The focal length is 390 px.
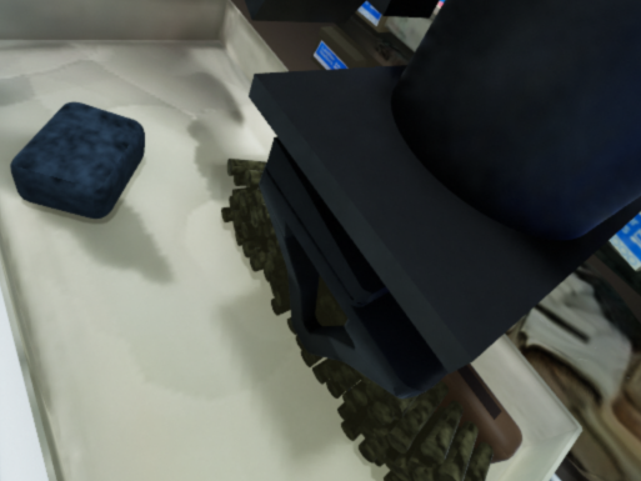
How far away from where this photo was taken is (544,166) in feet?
0.22

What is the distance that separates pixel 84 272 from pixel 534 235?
0.530ft

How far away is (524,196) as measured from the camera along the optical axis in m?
0.07

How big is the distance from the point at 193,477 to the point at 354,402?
0.194 ft

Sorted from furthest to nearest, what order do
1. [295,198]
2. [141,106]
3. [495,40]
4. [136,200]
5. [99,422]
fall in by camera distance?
[141,106], [136,200], [99,422], [295,198], [495,40]

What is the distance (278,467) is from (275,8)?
0.16 m

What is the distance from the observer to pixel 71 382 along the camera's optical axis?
13.9 centimetres

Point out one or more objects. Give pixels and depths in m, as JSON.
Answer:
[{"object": "small dark sponge", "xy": [94, 158], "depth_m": 0.161}]

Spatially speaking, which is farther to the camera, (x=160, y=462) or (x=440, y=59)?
(x=160, y=462)

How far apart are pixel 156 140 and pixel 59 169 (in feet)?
0.21

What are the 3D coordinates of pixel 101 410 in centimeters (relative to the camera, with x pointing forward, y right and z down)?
(13.8, -7.4, 5.6)

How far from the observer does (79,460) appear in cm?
13.0

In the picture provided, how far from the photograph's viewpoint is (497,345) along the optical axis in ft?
0.59

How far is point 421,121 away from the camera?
0.08 meters

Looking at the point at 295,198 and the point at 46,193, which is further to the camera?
the point at 46,193

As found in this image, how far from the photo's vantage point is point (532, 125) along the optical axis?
6.2 centimetres

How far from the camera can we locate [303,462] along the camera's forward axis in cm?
15.1

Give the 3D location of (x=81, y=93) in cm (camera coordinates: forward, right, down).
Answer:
(21.2, -13.4, -8.4)
